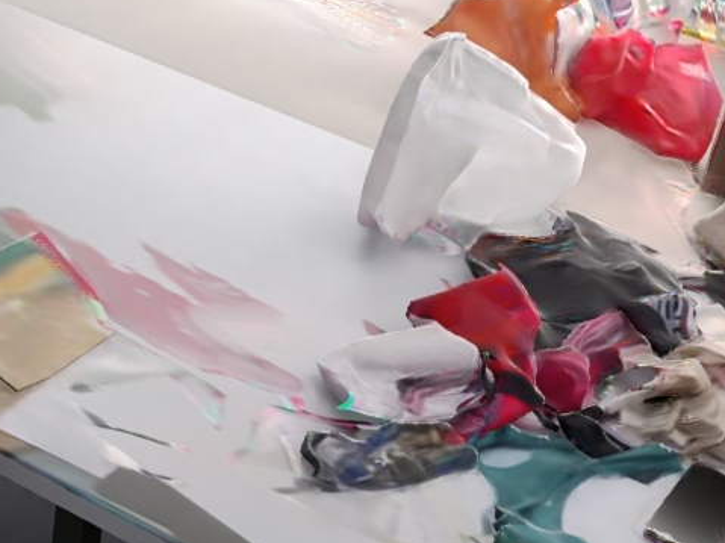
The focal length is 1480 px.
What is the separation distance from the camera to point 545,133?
1883 millimetres

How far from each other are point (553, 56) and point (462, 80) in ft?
1.82

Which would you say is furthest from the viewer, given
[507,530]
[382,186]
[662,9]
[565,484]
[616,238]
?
[662,9]

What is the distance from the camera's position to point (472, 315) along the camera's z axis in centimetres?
176.3

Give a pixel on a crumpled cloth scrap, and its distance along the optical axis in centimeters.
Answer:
[421,442], 162.1 centimeters

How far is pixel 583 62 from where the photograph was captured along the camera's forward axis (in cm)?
243.0

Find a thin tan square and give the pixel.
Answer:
(6, 312)

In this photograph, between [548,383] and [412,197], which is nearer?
[548,383]

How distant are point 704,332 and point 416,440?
435 mm

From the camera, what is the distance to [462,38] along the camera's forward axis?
1.88 metres

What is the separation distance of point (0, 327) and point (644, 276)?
815 millimetres

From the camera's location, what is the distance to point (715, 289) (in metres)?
2.06

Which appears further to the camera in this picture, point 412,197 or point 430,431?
point 412,197

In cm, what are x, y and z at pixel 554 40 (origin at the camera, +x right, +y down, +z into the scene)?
(31.4, -37.9, 242.1)

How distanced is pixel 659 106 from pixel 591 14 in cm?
19.4

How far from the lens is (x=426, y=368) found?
5.522 ft

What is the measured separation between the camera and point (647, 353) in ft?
5.93

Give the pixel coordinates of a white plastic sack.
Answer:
(427, 153)

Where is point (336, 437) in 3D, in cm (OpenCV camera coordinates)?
(-2.8, 17.9, 159.6)

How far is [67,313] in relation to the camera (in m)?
1.73
